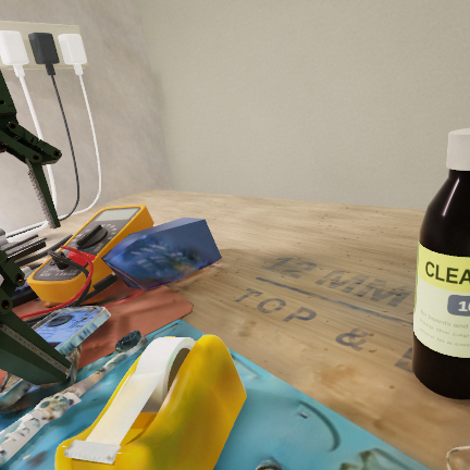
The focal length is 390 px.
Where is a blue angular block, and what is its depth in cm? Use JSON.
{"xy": [182, 242], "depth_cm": 46.9}
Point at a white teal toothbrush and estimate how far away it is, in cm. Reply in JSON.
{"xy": [2, 448], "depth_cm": 23.1}
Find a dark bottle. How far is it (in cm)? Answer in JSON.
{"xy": [469, 349], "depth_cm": 21.4}
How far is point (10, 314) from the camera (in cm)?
24.2
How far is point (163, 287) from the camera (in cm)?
43.8
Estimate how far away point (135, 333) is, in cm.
32.7
